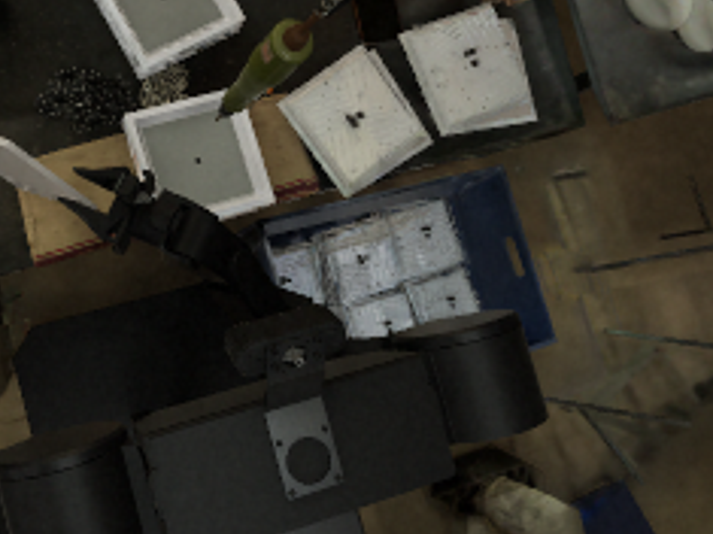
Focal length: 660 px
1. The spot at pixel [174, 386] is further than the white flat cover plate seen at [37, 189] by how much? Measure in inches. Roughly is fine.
24
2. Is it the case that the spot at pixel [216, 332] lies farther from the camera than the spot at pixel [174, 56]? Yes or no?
Yes
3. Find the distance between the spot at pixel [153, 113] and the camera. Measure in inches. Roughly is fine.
40
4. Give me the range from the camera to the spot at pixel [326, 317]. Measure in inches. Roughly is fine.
22
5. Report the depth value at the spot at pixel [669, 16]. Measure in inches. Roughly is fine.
62
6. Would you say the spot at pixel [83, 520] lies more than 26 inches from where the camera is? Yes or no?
No
